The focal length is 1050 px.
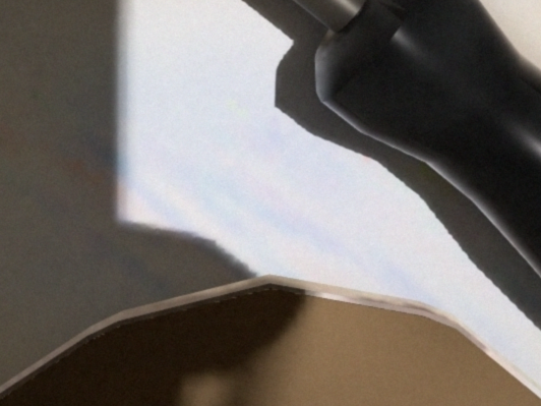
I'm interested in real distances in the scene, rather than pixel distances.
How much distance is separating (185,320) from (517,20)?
76 millimetres

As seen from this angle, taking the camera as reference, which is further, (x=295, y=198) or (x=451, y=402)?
(x=295, y=198)

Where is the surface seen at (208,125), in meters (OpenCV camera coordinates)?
(-0.008, -0.010, 0.136)

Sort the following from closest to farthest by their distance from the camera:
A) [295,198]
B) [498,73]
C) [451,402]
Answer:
1. [451,402]
2. [498,73]
3. [295,198]

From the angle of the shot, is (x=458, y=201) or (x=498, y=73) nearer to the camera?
(x=498, y=73)

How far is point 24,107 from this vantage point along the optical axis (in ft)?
0.441

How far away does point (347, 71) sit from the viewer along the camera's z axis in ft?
0.379

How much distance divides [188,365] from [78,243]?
0.066 meters

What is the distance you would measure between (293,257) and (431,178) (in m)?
0.021

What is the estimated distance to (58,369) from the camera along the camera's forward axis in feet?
0.253

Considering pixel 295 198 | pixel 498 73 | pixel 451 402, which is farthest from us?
pixel 295 198

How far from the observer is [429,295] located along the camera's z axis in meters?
0.145

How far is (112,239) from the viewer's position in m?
0.140

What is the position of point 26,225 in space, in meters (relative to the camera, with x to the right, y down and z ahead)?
(-0.033, 0.003, 0.139)

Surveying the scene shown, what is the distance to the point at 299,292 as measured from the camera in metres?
0.076

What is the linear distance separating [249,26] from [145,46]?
0.044 feet

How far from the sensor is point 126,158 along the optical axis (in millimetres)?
137

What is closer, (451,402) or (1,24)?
(451,402)

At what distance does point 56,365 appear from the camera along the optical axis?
7.7 centimetres

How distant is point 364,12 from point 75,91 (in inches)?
1.59

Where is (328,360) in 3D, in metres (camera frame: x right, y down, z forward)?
(0.004, 0.012, 0.078)

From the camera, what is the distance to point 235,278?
143mm
